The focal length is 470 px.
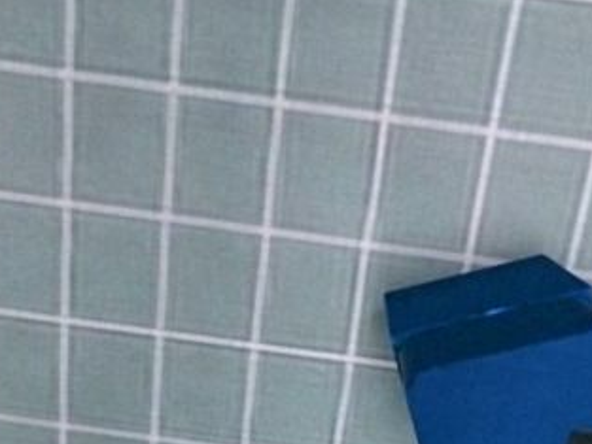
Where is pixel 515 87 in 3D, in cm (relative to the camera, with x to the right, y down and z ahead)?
(7.9, -4.7, 15.9)

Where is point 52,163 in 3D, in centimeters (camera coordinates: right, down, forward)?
(-8.8, -2.2, 18.9)

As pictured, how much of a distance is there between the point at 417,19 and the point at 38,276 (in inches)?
6.80

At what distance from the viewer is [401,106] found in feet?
0.54

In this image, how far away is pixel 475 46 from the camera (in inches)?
6.21

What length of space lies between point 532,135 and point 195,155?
0.12 meters

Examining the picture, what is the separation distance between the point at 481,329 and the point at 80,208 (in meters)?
0.15

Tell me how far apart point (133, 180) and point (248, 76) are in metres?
0.06

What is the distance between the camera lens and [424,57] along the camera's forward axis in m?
0.16

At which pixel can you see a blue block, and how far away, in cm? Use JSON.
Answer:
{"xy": [479, 409], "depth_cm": 11.9}

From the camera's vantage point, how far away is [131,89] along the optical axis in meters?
0.18

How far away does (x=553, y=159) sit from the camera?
16.1 centimetres

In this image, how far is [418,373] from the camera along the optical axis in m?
0.12

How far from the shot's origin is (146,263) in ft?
0.63

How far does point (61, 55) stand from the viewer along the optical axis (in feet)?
0.59
